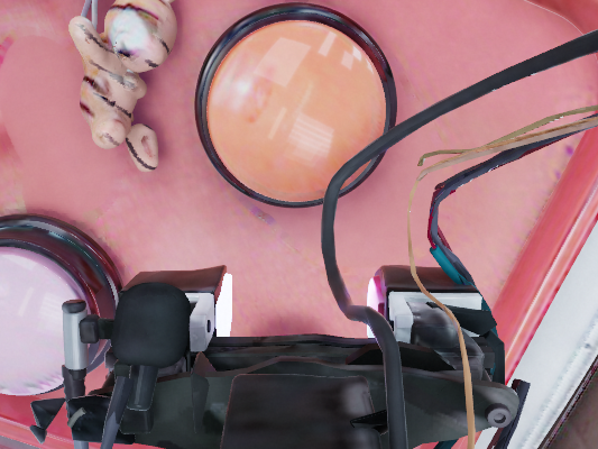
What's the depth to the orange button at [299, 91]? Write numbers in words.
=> Two hundred thirty-one millimetres.
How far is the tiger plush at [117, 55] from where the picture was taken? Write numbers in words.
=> Two hundred thirty-nine millimetres.
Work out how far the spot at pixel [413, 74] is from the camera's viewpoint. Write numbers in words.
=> Two hundred seventy millimetres.
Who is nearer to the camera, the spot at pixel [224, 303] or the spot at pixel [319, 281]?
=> The spot at pixel [224, 303].
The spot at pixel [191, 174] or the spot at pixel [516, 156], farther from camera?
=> The spot at pixel [191, 174].
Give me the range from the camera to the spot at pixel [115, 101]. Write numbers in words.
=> Two hundred forty-five millimetres.
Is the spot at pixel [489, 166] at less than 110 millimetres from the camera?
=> No.
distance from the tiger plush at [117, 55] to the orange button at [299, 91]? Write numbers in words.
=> Seventy-four millimetres.
